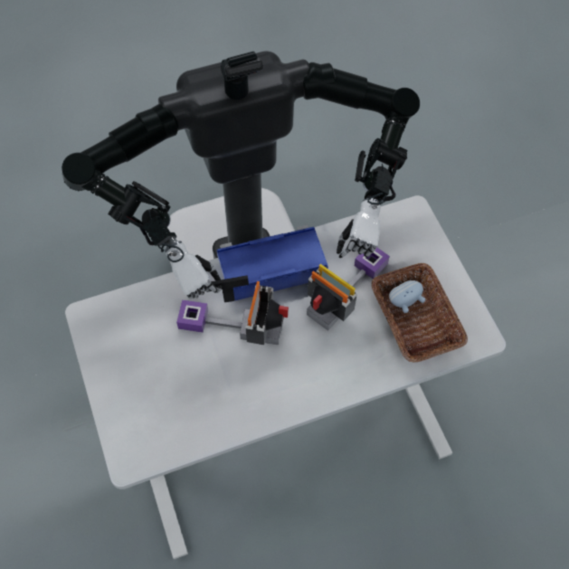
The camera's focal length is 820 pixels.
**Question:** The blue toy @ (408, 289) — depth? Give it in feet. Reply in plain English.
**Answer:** From the viewpoint of this photo, the blue toy @ (408, 289) is 8.0 ft away.

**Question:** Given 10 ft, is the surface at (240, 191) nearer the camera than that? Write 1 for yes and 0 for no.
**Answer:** 1

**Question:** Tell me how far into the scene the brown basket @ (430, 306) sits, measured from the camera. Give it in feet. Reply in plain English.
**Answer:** The camera sees the brown basket @ (430, 306) at a depth of 8.1 ft.

